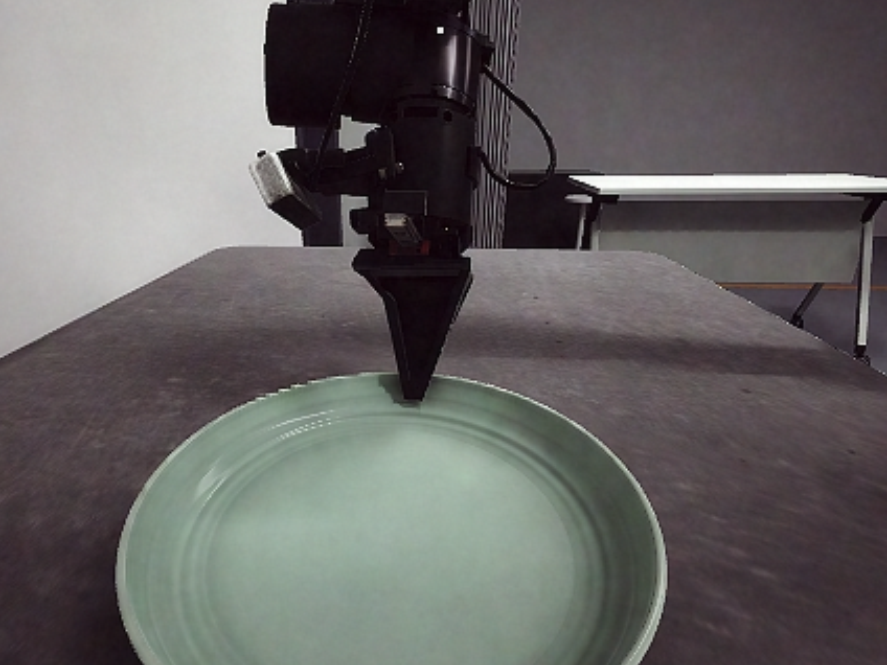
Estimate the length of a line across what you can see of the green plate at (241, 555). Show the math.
True size ≈ 18.0 cm
Opposite edges: (115, 577), (667, 577)
Apparent size = 667 - 115 = 552 px
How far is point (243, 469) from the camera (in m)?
0.25
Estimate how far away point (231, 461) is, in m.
0.25
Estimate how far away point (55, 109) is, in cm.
52.8
